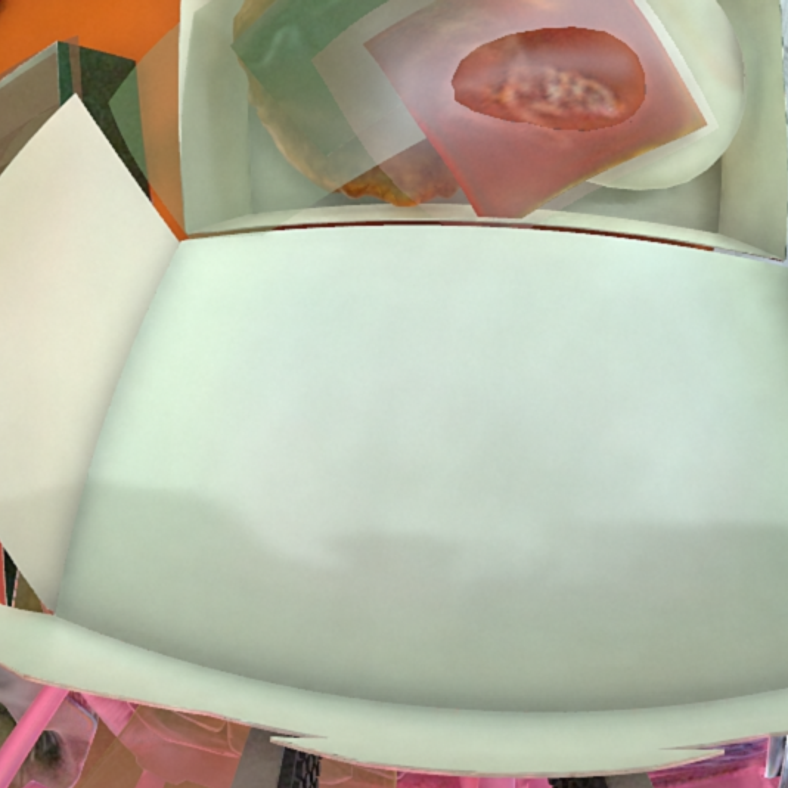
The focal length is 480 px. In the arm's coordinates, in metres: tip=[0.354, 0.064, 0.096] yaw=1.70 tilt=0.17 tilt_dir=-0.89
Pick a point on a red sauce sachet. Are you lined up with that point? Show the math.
Red sauce sachet: at (585, 77)
Going straight down, the gripper lands at: (456, 423)
Gap right in the image: about 0.031 m
Gap up in the image: about 0.123 m
Image right, in the arm's axes = (cos(yaw), sin(yaw)) = (cos(1.70), sin(1.70)) = (-0.129, 0.992)
Image up, in the arm's axes = (-sin(yaw), cos(yaw)) = (-0.992, -0.129)
Move = gap right * image right + gap up * image up = 0.031 * (-0.129, 0.992) + 0.123 * (-0.992, -0.129) = (-0.126, 0.015) m
Target = tip + move = (0.354, 0.064) + (-0.126, 0.015) = (0.228, 0.079) m
Length of the move = sqrt((-0.126)^2 + 0.015^2) = 0.127 m
Lined up (within 0.02 m)? 0.127 >= 0.02, so no
